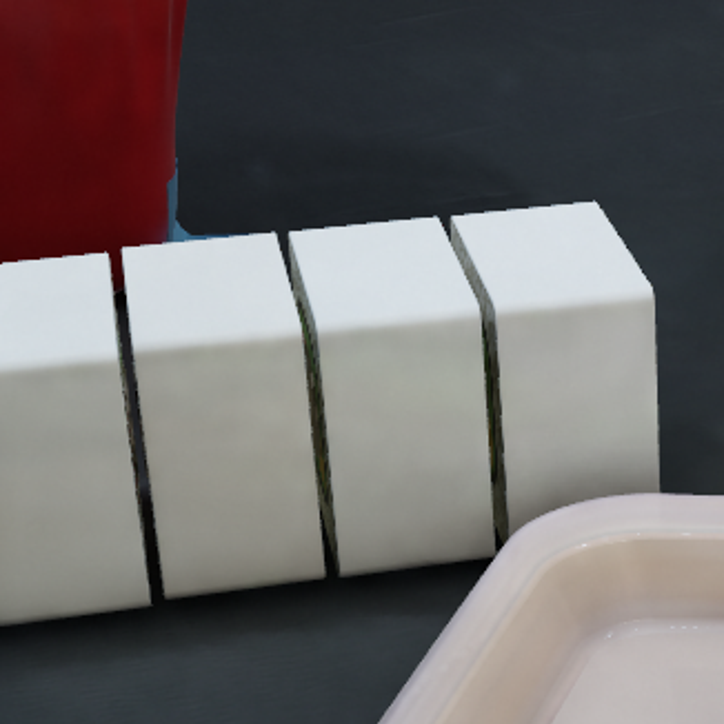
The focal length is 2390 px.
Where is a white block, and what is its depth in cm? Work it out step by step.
Pixel: (209, 420)
Opposite edges: (206, 240), (242, 588)
Span in the image = √((242 − 206)² + (588 − 240)²) = 350 px
Physical span ≈ 4.9 cm
Depth = focal length × physical span ÷ span in the image = 2390 × 4.9 ÷ 350 = 33.5 cm
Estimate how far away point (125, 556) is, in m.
0.310
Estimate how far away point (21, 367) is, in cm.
29.6
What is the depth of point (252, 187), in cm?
46.7
